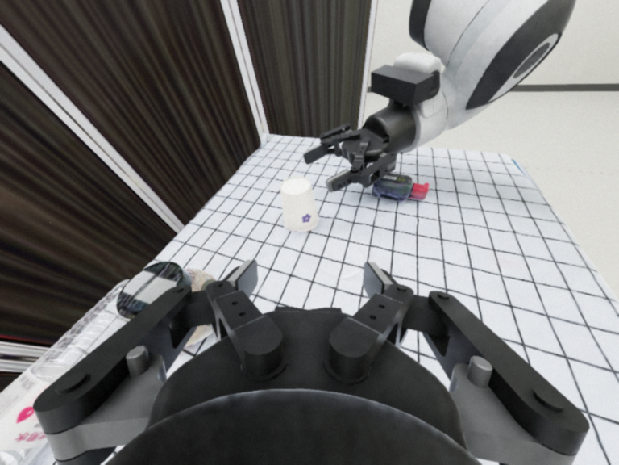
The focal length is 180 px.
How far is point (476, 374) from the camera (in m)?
0.057
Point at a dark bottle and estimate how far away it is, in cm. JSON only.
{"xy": [399, 192], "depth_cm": 35.5}
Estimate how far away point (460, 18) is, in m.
0.212
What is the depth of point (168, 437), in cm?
2.2
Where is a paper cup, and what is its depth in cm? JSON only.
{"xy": [289, 186], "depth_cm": 31.0}
